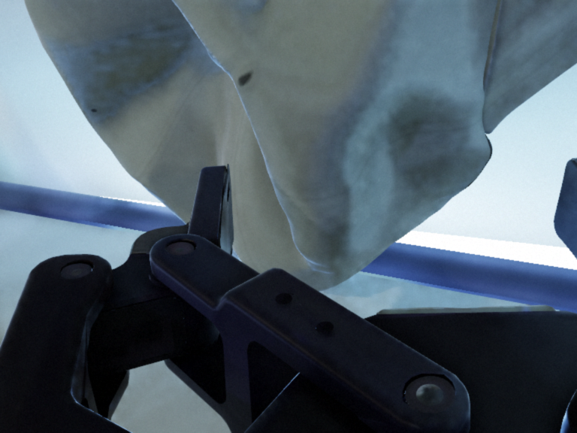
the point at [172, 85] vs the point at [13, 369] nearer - The point at [13, 369].
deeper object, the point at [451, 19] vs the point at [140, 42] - The point at [140, 42].
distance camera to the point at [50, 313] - 100 mm.
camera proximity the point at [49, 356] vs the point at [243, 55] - The point at [49, 356].
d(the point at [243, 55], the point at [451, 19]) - 53 mm.
